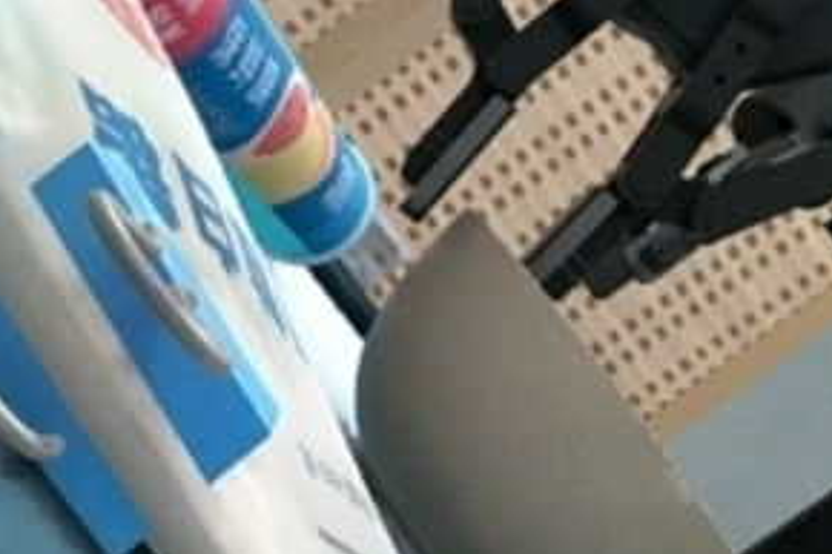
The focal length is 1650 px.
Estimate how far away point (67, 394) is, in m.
0.150
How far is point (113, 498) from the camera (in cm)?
15.1
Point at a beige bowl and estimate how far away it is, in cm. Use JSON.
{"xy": [477, 486], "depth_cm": 37.3}
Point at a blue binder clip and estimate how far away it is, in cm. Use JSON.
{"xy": [144, 288], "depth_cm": 12.9}
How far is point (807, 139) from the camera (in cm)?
88.8
